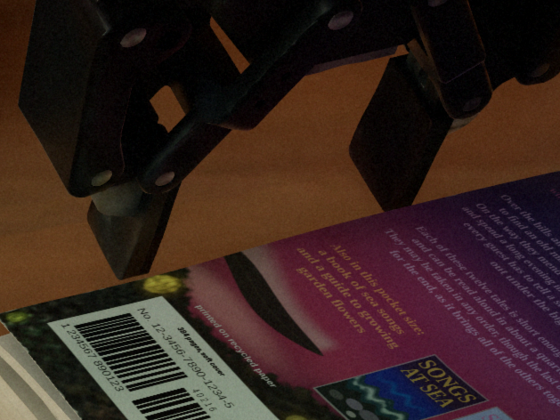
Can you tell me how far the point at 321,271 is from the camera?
60.3cm

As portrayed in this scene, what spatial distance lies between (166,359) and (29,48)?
2.88 inches

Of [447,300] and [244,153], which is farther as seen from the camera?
[244,153]

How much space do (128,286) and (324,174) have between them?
13.5 centimetres

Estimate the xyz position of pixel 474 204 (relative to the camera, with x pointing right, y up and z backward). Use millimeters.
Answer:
(47, 1, -633)

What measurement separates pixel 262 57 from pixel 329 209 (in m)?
0.138

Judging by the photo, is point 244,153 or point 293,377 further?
point 244,153

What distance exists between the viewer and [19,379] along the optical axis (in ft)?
1.902

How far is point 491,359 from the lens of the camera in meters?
0.581

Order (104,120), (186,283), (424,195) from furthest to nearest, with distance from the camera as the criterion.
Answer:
(424,195) → (186,283) → (104,120)

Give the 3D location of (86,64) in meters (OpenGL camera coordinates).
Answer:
(-0.040, 0.030, -0.542)

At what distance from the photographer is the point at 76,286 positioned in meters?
0.657

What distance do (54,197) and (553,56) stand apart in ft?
0.481

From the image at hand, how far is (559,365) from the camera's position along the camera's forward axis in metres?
0.581

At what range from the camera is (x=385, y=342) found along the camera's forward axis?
0.584 m

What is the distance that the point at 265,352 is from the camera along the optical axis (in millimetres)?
576

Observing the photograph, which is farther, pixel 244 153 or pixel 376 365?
pixel 244 153

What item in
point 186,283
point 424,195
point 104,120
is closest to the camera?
point 104,120

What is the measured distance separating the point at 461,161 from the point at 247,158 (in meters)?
0.059

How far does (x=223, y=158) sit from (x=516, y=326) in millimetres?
151

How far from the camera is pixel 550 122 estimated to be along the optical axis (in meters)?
0.752

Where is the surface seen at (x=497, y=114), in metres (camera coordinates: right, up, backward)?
(0.062, 0.027, -0.755)

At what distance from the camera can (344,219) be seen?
2.281 ft
